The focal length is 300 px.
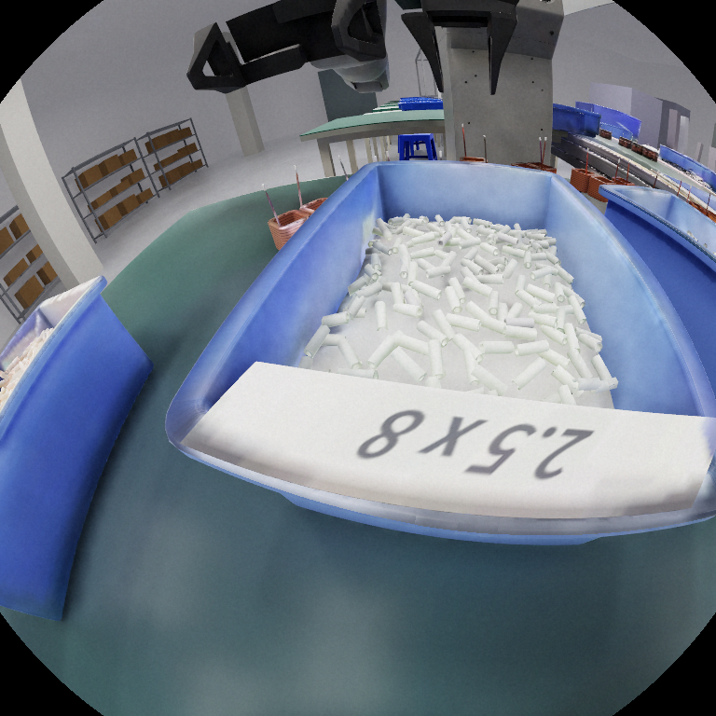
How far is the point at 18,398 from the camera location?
0.202 feet

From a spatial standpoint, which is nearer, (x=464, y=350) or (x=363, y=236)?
(x=464, y=350)

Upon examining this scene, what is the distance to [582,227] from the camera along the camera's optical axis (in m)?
0.087

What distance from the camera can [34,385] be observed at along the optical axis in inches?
2.87

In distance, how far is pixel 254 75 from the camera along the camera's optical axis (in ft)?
0.522

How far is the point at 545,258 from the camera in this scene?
0.109 meters

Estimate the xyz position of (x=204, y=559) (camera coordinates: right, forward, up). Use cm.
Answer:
(-5.2, 7.8, -6.9)

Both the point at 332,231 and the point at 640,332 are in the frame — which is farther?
the point at 332,231

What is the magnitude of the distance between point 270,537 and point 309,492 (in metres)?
0.064

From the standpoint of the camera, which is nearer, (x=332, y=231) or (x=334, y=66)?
(x=332, y=231)

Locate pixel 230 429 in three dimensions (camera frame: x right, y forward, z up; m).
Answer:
(-0.020, 0.044, -0.011)

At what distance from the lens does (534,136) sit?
36.5 centimetres

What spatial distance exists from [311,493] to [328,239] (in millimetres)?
82

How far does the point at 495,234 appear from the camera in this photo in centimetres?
12.5

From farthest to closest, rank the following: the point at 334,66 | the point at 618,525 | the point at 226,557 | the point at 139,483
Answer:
1. the point at 334,66
2. the point at 139,483
3. the point at 226,557
4. the point at 618,525

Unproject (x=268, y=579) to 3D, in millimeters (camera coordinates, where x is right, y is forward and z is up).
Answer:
(-28, 73, -68)

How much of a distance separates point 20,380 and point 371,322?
0.139m

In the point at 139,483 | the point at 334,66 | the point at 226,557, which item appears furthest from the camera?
the point at 334,66

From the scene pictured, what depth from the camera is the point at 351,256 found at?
11.8 cm

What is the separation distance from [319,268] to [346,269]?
0.025 metres

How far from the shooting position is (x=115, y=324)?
11.8 cm

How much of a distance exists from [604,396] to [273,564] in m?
0.110

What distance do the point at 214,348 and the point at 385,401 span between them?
0.125 ft
